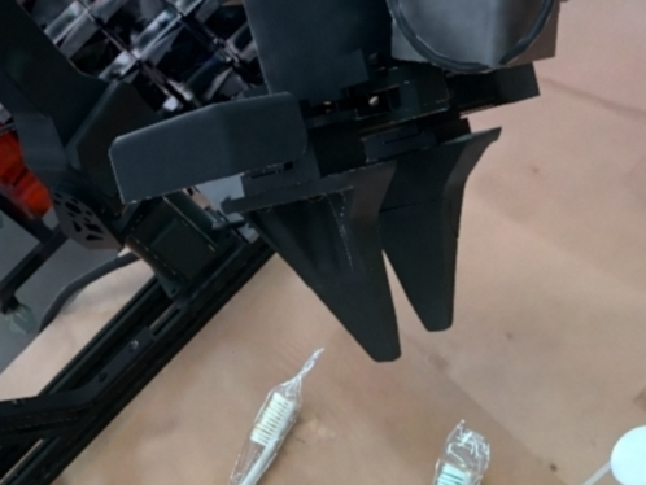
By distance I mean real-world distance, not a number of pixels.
est. distance the spot at column 79, row 191 to the spot at column 540, row 298 ... 29.0cm
the spot at column 520, row 184 to the spot at column 393, row 81 dist ... 26.4cm
the spot at column 540, row 298 behind the spot at column 454, row 36 (depth) ... 20.7cm
point-to-point distance the spot at column 454, row 36–the spot at column 361, row 9 ... 4.1cm
the spot at column 393, row 81 vs the spot at column 574, row 315 closest ... the spot at column 393, row 81
the spot at column 361, row 9 observed depth ... 30.0cm
the spot at column 79, row 191 depth ... 57.7cm
